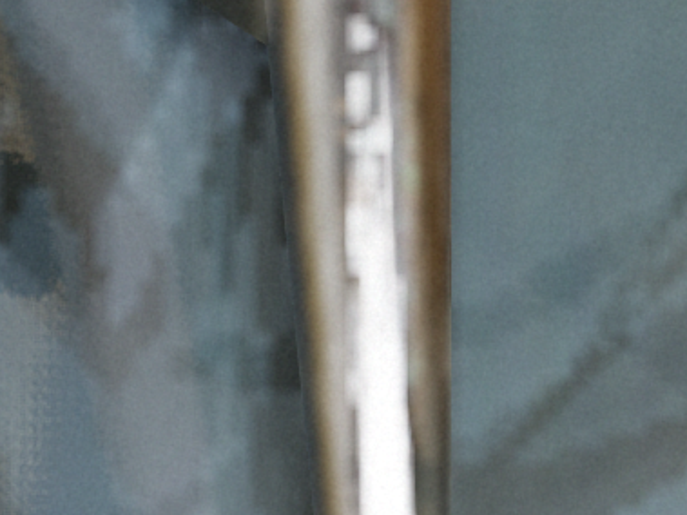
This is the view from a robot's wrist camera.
1. how much deeper in the frame is point <624, 234> than point <144, 107>
Options: 6.7 centimetres | 10.0 centimetres
6.7 centimetres
2. Point <343, 196> — depth?
Options: 7.0 centimetres | 11.9 centimetres | 4.1 centimetres | 20.3 centimetres
11.9 centimetres
3. In three-dimensional space, how far apart are point <236, 69> and point <593, 174>?
Options: 4.1 centimetres | 6.8 centimetres | 11.5 centimetres
6.8 centimetres
4. Is point <593, 174> in front of point <236, 69>, as seen from the camera?
Options: No | Yes
No
5. What is the true 3D distance from point <149, 116> to point <367, 323>?
Options: 1.8 centimetres | 3.5 centimetres | 0.9 centimetres | 0.4 centimetres
3.5 centimetres
